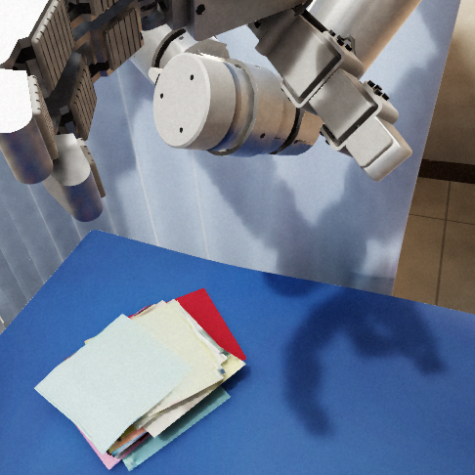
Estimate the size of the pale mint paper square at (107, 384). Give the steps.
Physical size: about 13.9 cm
Edge pixels: (71, 421), (154, 338)
Size in pixels = sqrt((154 - 71)^2 + (421 - 338)^2) = 117 px
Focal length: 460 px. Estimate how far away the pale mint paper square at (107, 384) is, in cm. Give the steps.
Depth = focal length * physical size / size in pixels = 460 * 13.9 / 117 = 54.6 cm
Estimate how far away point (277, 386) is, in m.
0.565
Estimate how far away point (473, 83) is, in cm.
176.7
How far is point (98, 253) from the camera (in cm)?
80.1
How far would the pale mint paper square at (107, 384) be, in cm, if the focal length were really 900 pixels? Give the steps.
Depth = focal length * physical size / size in pixels = 900 * 13.9 / 117 = 106.9 cm
